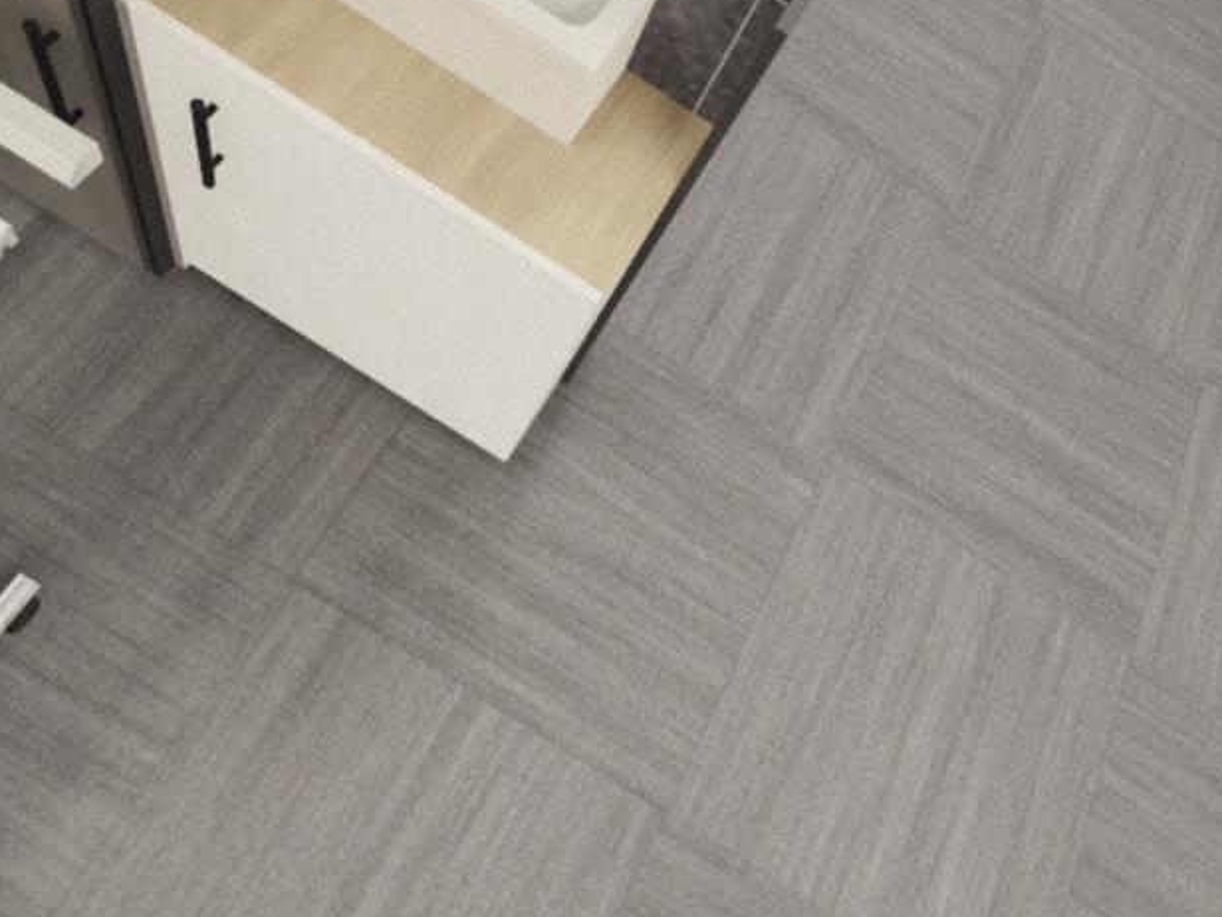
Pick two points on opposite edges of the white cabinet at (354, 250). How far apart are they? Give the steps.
Real size: about 45.5 cm
Edges: (153, 122), (553, 378)
Apparent size = sqrt((553 - 153)^2 + (378 - 122)^2) = 475 px
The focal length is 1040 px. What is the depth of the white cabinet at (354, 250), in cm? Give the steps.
Depth = focal length * real size / apparent size = 1040 * 45.5 / 475 = 99.6 cm
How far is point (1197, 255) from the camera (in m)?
1.780
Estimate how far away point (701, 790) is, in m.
1.210
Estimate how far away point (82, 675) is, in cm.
108.1
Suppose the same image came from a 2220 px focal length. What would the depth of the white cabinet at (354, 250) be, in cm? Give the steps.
Depth = focal length * real size / apparent size = 2220 * 45.5 / 475 = 212.7 cm
